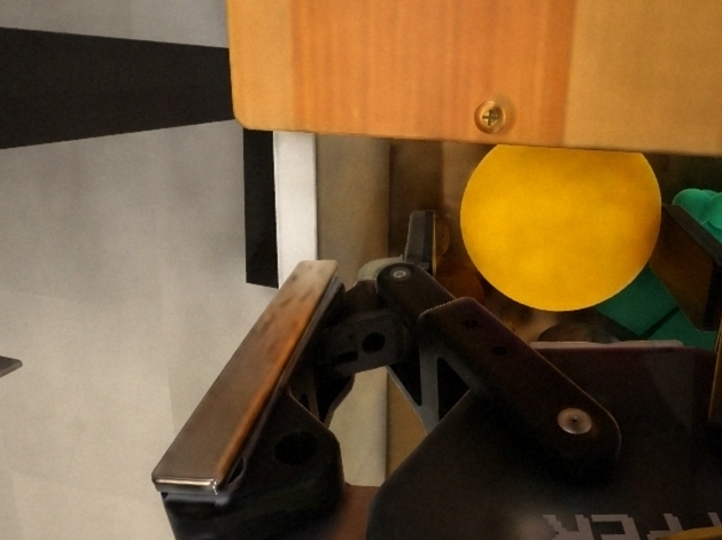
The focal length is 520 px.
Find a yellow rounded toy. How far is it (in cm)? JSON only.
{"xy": [567, 197], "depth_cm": 14.0}
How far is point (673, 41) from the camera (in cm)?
9.9
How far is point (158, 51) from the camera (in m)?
0.485
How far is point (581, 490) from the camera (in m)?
0.070
